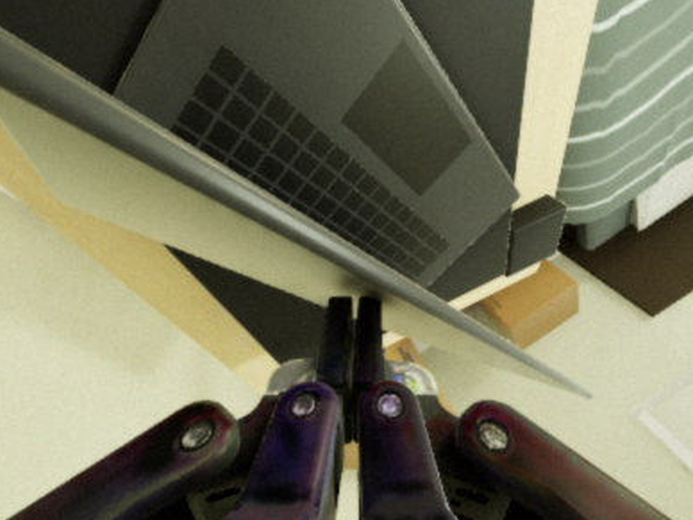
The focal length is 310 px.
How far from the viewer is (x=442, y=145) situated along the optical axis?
0.908ft

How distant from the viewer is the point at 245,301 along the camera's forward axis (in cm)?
33.2

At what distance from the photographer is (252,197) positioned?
2.01 inches

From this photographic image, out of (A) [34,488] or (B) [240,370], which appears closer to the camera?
(B) [240,370]

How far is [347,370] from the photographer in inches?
2.76

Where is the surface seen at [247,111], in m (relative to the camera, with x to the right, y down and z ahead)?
(-0.065, -0.098, 0.216)

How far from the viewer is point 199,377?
1087 mm

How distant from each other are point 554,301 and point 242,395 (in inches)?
65.85

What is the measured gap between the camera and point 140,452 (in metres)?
0.05

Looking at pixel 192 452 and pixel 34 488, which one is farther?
pixel 34 488

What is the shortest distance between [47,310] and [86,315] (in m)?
0.09

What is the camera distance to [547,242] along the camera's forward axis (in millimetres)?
519

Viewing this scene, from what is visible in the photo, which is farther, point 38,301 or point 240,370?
point 38,301

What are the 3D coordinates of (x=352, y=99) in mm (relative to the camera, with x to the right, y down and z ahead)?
(6, -117, 232)

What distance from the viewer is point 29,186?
29.5 cm

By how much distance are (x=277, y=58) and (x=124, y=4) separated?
0.267 feet

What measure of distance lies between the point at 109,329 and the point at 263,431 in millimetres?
1119

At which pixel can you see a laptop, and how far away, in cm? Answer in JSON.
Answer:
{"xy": [336, 92], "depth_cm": 22.5}
